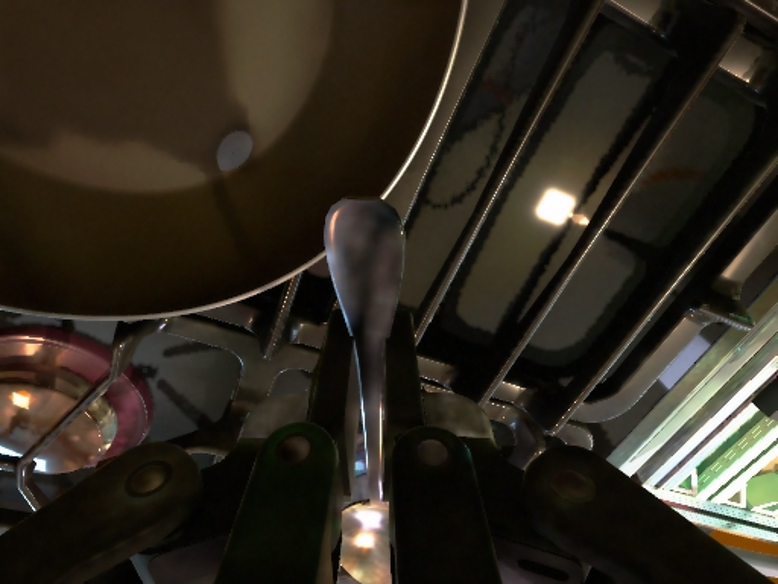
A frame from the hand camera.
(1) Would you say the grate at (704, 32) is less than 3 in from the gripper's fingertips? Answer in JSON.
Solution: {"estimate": false}
